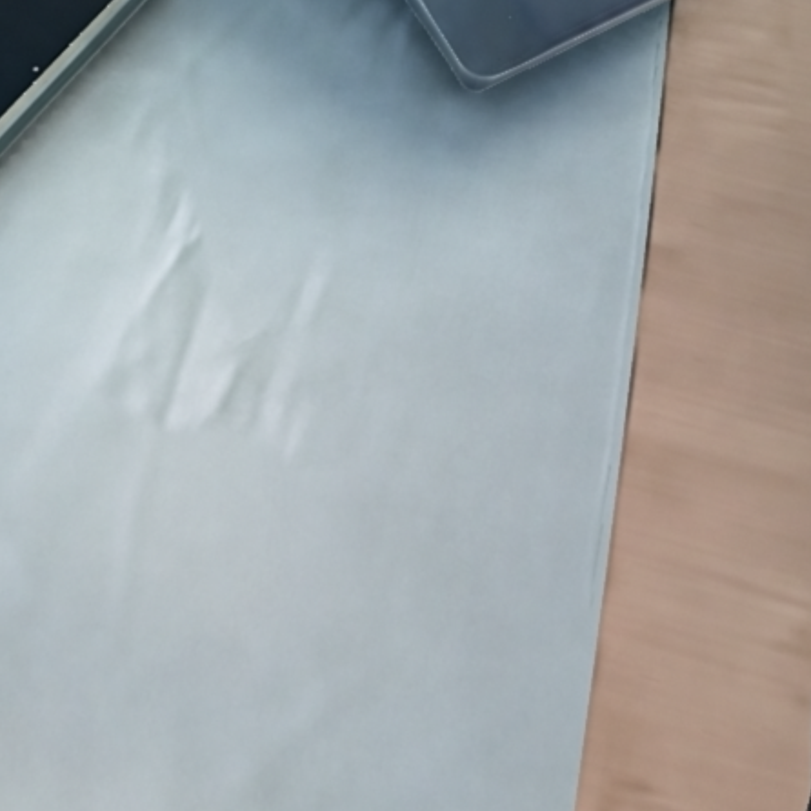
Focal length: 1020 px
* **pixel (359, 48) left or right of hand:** right
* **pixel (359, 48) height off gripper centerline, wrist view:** up 19 mm
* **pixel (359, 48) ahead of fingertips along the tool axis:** 204 mm
